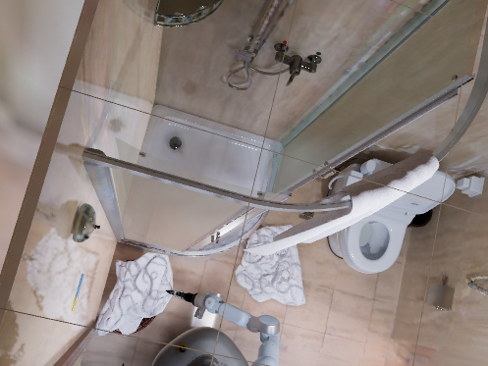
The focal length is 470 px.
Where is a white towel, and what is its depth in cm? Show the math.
Pixel: (122, 310)
Edges: (113, 288), (165, 305)
Size in pixels = sqrt((165 - 113)^2 + (305 - 288)^2) = 55 px
True size: about 30.0 cm
Distance = focal length * true size / size in pixels = 470 * 30.0 / 55 = 256.4 cm
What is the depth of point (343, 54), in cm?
196.3
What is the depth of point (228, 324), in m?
3.066
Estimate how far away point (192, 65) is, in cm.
235.9
